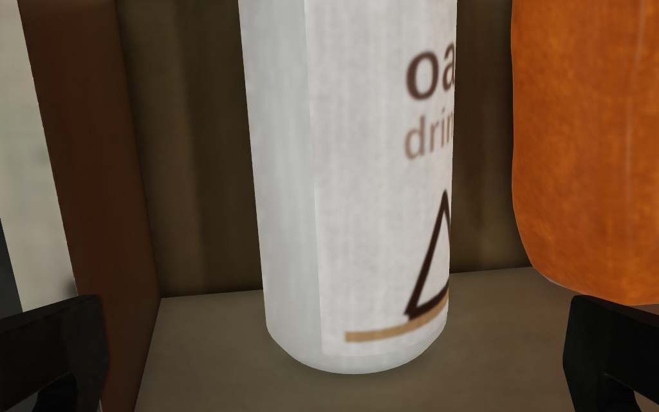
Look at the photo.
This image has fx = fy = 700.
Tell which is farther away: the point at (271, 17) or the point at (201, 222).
The point at (201, 222).
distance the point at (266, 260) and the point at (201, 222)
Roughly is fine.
Approximately 5 centimeters.
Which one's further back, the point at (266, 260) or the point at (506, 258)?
The point at (506, 258).
